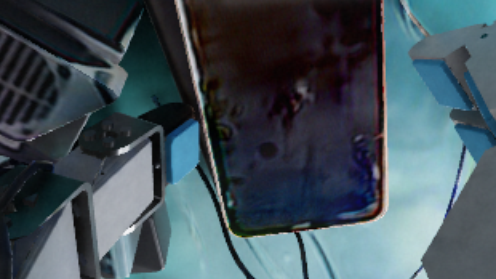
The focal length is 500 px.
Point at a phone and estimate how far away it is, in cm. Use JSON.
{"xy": [319, 145], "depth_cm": 21.3}
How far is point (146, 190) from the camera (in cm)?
18.1
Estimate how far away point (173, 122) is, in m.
0.19
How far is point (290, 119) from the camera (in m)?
0.21
